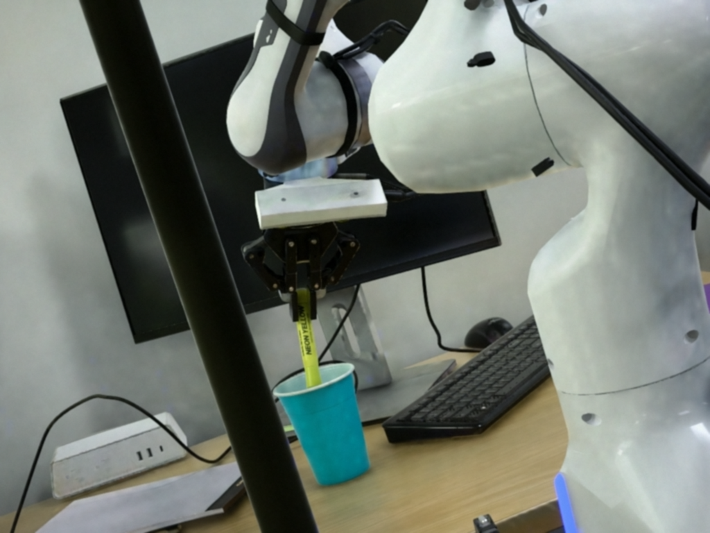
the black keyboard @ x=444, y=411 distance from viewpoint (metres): 1.56
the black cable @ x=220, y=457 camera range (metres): 1.76
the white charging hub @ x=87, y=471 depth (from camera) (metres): 1.80
